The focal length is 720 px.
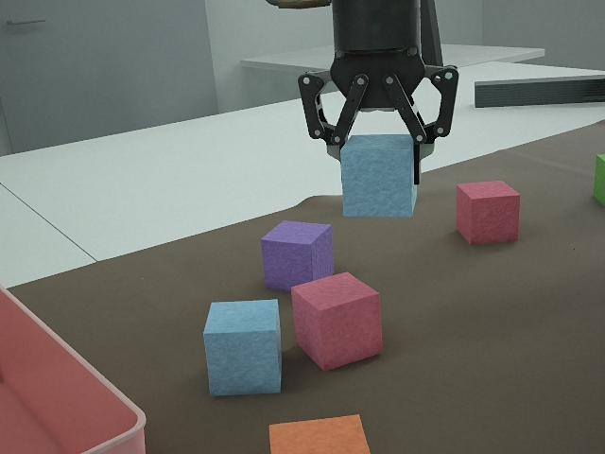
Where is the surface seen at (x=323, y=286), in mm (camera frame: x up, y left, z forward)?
(-56, -20, 679)

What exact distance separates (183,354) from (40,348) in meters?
0.17

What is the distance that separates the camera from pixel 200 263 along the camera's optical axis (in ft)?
2.99

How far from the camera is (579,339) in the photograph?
67.4 cm

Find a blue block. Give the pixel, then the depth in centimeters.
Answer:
(378, 190), 63.2 centimeters

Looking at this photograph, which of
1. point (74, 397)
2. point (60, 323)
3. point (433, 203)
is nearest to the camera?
point (74, 397)

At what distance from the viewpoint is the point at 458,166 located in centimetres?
122.8

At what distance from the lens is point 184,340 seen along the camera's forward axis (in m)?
0.72

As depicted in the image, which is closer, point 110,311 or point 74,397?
point 74,397

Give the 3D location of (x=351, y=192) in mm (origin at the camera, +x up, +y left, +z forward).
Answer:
(31, -43, 638)

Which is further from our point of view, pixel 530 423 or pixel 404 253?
pixel 404 253

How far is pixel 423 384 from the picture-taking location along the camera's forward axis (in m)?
0.62

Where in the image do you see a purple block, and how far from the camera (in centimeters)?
(285, 269), 80.5 centimeters

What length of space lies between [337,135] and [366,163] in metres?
0.04

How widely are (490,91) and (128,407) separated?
1401 mm

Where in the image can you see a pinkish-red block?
(494,206)

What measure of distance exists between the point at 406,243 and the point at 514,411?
0.37m

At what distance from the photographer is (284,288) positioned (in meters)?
0.81

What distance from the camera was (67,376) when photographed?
0.52m

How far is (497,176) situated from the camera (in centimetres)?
116.3
